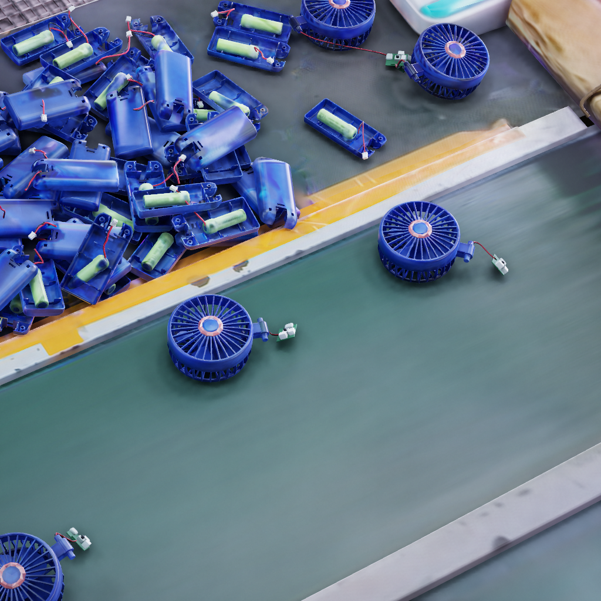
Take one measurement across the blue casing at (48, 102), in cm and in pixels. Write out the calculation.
Actual size ≈ 7.8 cm
Opposite edges: (9, 114), (77, 95)
Apparent size = √((77 − 9)² + (114 − 95)²) = 71 px
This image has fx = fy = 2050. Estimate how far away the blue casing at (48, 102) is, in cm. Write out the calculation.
Distance = focal length × actual size ÷ apparent size = 2050 × 7.8 ÷ 71 = 225.2 cm
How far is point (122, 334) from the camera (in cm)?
211.1
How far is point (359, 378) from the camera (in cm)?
211.2
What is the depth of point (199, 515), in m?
1.99
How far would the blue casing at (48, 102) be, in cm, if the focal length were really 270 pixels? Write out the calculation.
Distance = focal length × actual size ÷ apparent size = 270 × 7.8 ÷ 71 = 29.7 cm
